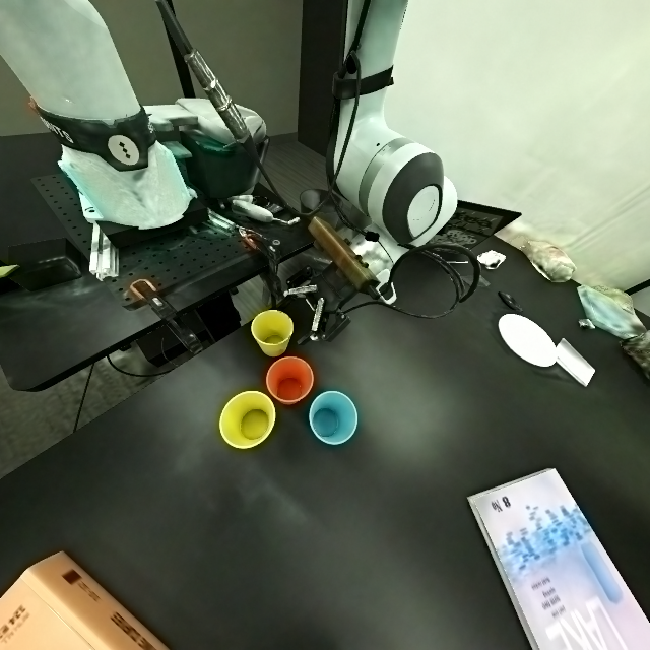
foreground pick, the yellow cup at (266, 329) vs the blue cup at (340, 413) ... the blue cup
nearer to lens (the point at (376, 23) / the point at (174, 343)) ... the point at (376, 23)
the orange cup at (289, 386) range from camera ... 16.4 inches
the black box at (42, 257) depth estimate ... 13.1 inches
